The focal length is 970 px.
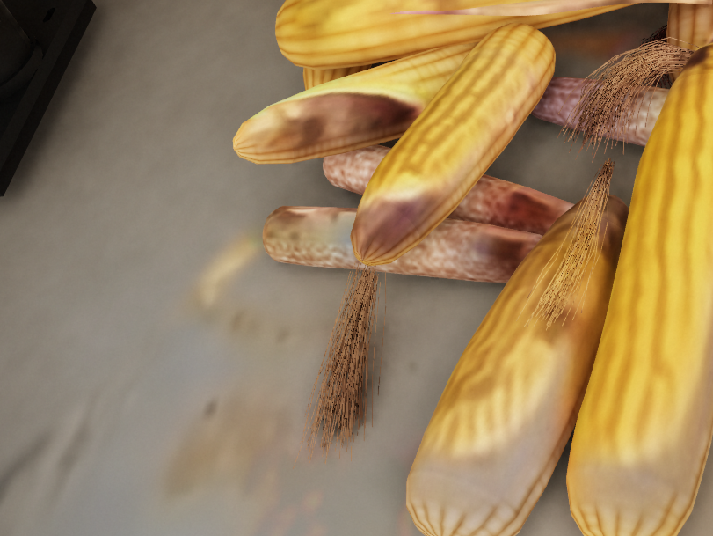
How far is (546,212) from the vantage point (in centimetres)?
45.1

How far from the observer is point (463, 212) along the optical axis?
47.3 centimetres

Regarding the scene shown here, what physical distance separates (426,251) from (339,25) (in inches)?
5.27

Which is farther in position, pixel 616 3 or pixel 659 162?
pixel 616 3

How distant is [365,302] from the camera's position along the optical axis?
1.415 feet

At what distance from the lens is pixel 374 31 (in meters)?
0.50

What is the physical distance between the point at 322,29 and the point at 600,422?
260mm

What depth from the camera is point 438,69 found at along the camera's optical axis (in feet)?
1.63

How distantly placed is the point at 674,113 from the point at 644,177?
1.27 inches

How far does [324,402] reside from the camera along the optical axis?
17.57 inches

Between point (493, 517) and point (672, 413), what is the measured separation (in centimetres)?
7.5

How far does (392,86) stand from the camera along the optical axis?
1.605 ft

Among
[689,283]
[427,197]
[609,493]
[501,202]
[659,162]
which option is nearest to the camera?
[609,493]

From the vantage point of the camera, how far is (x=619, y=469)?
0.34 m

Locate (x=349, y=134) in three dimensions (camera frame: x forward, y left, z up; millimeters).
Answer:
(484, 3, 66)

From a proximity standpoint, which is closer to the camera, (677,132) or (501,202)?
(677,132)

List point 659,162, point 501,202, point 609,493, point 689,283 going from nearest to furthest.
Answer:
point 609,493, point 689,283, point 659,162, point 501,202

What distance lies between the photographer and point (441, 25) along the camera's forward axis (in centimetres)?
49.5

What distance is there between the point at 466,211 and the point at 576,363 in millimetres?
116

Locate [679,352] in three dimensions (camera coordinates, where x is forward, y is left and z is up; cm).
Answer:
(35.8, -12.0, -3.1)

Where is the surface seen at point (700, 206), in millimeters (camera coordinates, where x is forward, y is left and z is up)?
(386, -138, 25)

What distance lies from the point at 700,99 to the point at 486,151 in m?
0.10

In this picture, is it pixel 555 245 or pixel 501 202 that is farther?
pixel 501 202
